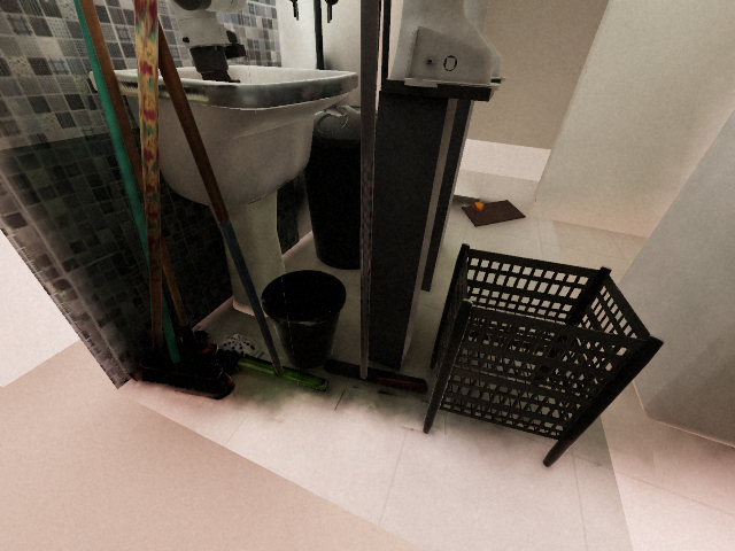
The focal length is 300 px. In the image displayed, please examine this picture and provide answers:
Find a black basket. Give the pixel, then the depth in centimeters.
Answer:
[463, 307], 59.3 centimeters

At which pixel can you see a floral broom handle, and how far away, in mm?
[152, 140], 470 mm

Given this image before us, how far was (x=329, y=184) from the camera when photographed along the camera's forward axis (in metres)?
1.252

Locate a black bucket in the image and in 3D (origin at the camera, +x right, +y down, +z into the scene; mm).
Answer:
[311,311], at (-207, 134, 1123)

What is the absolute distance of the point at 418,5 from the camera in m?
0.525

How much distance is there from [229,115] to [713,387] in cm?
136.2

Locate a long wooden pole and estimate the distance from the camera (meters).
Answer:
(240, 265), 0.656 meters

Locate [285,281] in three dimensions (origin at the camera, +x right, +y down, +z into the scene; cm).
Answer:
(-27.9, 2.1, 102.6)

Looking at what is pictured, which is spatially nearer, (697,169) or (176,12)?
(176,12)

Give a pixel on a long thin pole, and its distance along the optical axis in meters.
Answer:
(370,46), 0.398 meters

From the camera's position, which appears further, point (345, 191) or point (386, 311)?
point (345, 191)

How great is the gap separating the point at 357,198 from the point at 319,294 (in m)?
0.460

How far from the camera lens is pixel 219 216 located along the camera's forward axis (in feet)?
1.882

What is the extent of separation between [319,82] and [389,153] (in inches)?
9.21

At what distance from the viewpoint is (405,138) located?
63.4cm

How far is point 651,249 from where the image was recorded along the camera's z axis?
3.705ft

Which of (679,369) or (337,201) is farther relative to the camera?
(337,201)

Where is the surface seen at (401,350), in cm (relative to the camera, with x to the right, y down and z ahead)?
(11.1, 24.6, 98.8)

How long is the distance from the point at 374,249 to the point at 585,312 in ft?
1.865

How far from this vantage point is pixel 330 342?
100.0 centimetres

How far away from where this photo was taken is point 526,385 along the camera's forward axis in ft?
2.226

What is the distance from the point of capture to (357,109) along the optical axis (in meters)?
1.306
